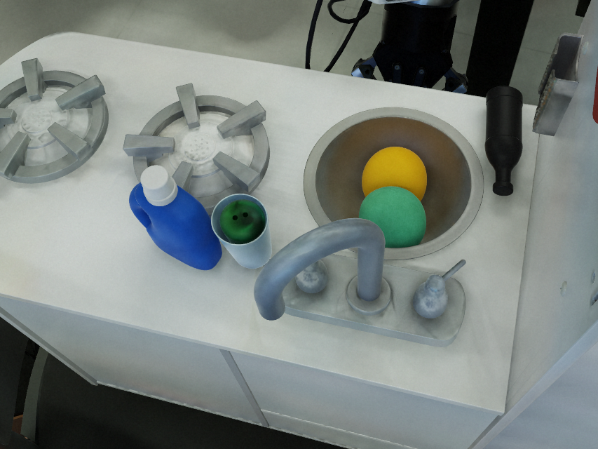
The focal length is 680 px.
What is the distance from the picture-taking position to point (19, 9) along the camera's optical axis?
200.1cm

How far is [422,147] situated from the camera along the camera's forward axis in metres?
0.683

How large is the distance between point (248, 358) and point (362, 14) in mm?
442

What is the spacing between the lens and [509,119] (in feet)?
2.037

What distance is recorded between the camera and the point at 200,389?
0.802 m

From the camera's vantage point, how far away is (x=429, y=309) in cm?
53.8

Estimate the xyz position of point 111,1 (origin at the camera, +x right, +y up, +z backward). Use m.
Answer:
(-0.548, 0.654, -1.991)

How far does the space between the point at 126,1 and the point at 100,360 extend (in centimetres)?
145.7

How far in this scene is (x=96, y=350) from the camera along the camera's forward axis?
758mm

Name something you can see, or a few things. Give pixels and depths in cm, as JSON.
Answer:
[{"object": "tap spout", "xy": [318, 239], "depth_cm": 43.1}, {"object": "black bottle", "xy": [501, 99], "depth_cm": 63.2}, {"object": "tap knob", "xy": [425, 295], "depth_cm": 53.0}, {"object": "blue detergent bottle", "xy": [177, 236], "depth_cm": 54.3}]

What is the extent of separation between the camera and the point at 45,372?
100.5 cm

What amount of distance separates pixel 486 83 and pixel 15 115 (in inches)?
33.49

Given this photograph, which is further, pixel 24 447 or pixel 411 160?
pixel 24 447

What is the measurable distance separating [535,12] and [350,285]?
155.8 centimetres

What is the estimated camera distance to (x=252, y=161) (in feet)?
2.105

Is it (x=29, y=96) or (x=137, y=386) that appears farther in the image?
(x=137, y=386)

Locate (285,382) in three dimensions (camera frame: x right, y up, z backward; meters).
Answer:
(-0.013, -0.151, -0.656)

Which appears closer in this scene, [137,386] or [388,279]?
[388,279]
